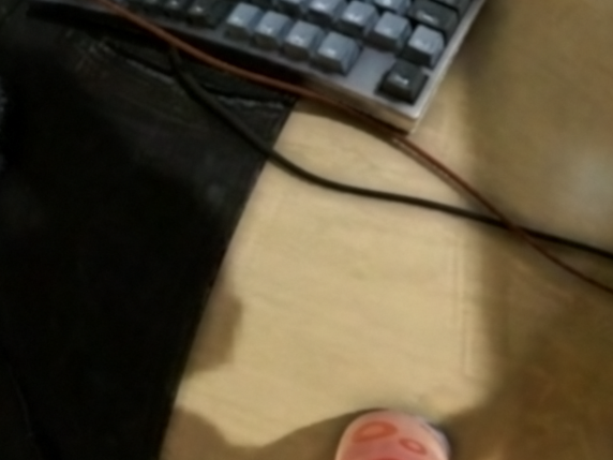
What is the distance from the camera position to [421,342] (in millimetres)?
215

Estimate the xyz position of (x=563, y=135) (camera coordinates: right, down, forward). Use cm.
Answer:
(14.6, -6.0, 20.4)

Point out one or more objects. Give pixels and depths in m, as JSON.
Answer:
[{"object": "black keyboard cable", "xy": [369, 194], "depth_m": 0.221}, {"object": "reddish-brown mouse cable", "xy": [495, 209], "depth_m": 0.203}]

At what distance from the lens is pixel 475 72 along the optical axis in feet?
0.71

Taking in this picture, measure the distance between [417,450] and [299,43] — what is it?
0.665ft

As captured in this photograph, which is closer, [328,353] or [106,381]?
[328,353]

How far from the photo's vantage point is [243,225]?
24.0 centimetres

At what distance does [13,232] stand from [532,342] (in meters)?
0.38

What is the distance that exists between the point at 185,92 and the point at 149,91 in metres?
0.03

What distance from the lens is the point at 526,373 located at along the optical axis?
0.20 meters

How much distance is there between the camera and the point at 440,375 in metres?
0.21

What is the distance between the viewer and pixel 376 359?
0.722ft

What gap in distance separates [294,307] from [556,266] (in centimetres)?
15.3

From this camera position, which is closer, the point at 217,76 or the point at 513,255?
the point at 513,255

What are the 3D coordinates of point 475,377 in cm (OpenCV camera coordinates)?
(9.4, 8.3, 20.8)

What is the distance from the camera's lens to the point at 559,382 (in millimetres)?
197

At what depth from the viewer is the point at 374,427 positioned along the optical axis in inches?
7.29

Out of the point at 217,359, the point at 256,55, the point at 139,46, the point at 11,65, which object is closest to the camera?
the point at 256,55
